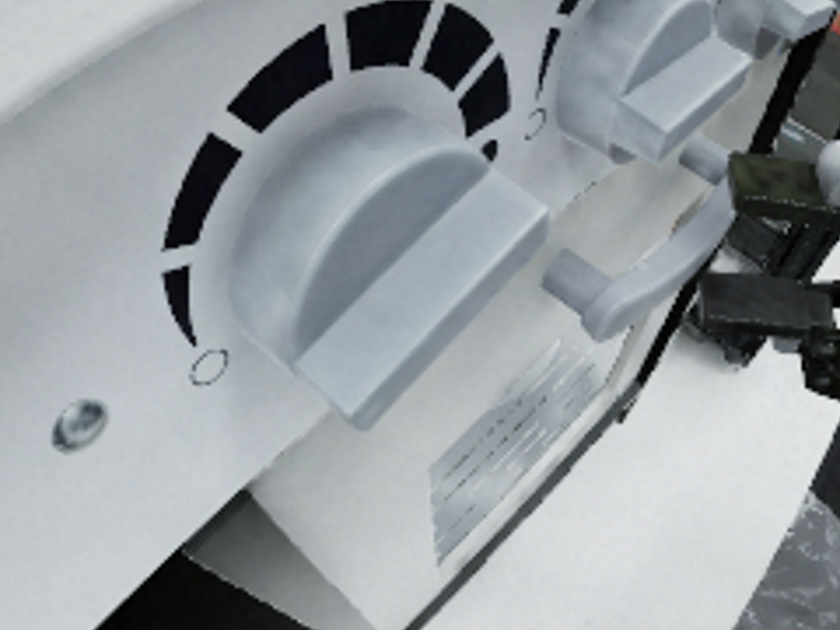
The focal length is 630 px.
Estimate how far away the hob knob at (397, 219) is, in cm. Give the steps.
Actual size ≈ 3.6 cm
Edges: (269, 355), (469, 144)
Apparent size = √((469 - 269)² + (355 - 144)²) = 291 px
Distance = focal length × actual size / apparent size = 630 × 3.6 / 291 = 7.8 cm
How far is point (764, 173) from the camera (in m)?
0.15
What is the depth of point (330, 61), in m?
0.06
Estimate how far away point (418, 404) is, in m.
0.16
